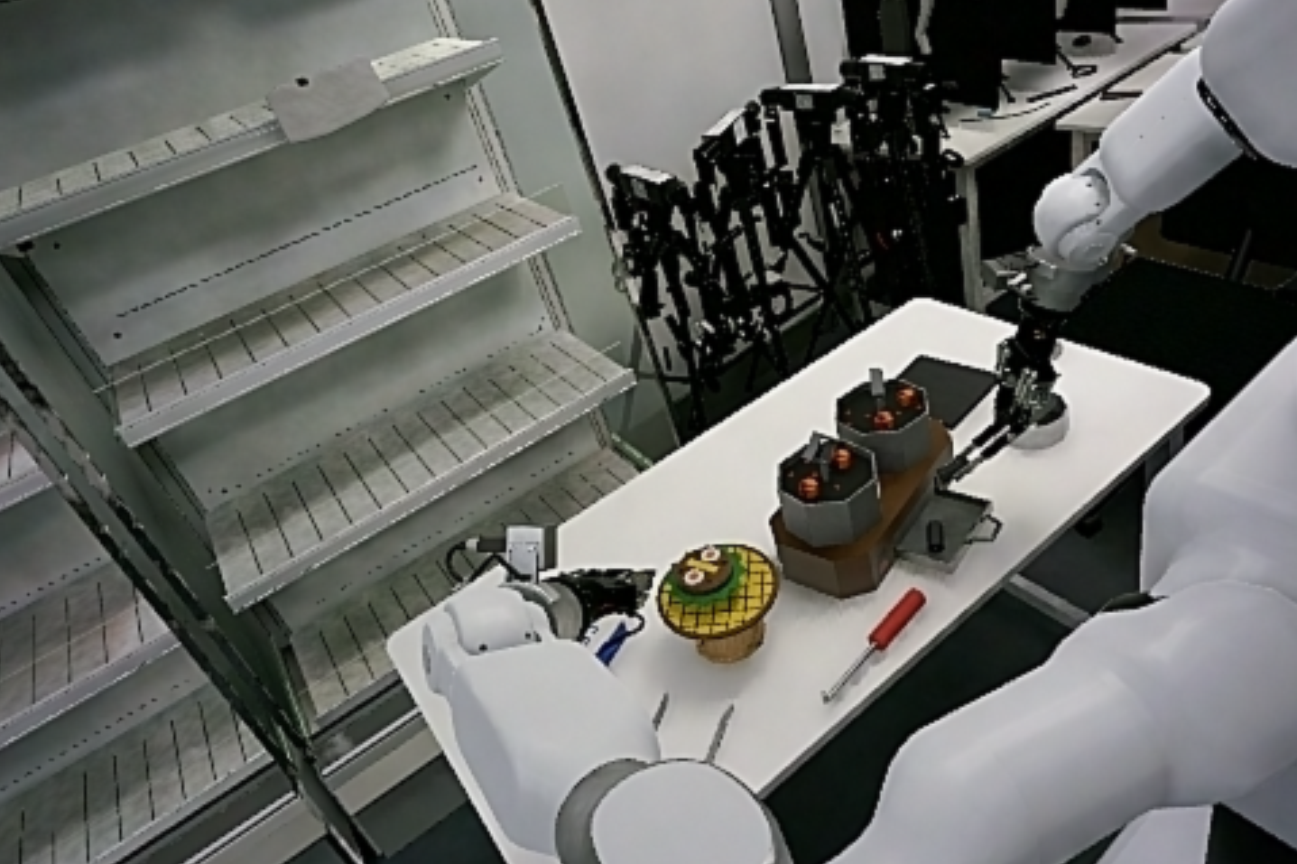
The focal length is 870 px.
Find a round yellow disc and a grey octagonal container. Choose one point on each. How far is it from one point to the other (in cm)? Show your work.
Round yellow disc: pixel (732, 613), depth ≈ 107.4 cm
Grey octagonal container: pixel (851, 486), depth ≈ 115.3 cm
Offset across the image ≈ 21.9 cm
Depth offset = 115.3 - 107.4 = 7.9 cm
Straight-line distance = √(offset across the image² + depth offset²) = √(21.9² + 7.9²) = 23.3 cm
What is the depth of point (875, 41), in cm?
269.1
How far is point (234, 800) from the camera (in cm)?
165.3
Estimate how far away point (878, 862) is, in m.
0.42
